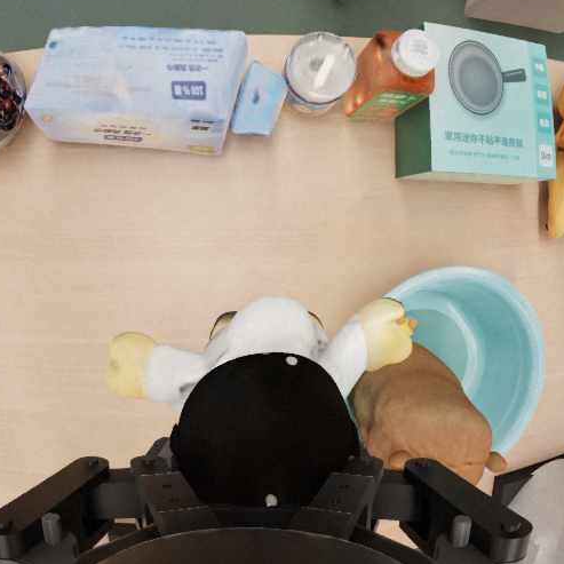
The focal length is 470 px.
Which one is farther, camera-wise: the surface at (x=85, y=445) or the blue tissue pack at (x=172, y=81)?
the surface at (x=85, y=445)
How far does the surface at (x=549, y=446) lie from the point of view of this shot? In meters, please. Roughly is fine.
0.58m
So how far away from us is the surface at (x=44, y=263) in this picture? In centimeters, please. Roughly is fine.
46cm
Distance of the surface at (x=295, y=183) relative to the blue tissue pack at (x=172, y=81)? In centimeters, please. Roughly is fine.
17cm
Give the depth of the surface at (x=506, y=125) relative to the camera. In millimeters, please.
410mm
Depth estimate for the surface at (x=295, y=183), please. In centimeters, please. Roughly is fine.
48cm
